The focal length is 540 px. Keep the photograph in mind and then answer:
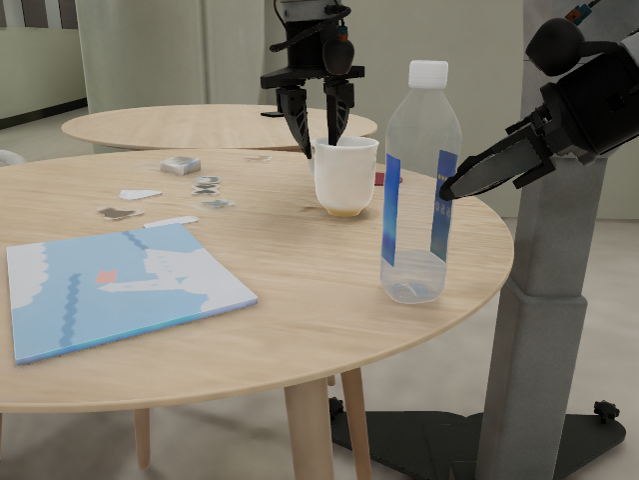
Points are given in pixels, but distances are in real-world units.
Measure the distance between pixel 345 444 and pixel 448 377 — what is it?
51.8cm

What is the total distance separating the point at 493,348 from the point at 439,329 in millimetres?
660

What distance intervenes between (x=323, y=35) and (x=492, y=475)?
2.938 feet

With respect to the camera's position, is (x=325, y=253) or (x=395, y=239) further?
(x=325, y=253)

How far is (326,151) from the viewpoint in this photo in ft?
2.424

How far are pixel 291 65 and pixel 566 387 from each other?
0.754 meters

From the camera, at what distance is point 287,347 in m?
0.446

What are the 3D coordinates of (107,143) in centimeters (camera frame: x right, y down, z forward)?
(-51.3, -23.3, 131.3)

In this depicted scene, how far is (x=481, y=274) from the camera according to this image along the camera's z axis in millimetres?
595

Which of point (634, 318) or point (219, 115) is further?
point (634, 318)

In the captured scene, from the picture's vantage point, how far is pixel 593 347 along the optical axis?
1.984 metres

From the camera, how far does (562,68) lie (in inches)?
17.23

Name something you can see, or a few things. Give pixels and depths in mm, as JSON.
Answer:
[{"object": "white mug", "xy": [343, 165], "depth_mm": 736}, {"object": "clear bottle", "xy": [425, 227], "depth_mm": 492}, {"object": "small grey box", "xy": [181, 163], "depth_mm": 1014}, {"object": "light blue rectangular slab", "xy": [137, 282], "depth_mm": 549}, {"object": "brown sticker", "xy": [116, 213], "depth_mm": 770}]

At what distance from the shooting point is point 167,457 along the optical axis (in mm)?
1425

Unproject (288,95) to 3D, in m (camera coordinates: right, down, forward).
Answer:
(-0.040, -0.183, 0.690)

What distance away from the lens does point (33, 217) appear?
755 millimetres

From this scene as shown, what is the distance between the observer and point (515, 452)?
1.043 m
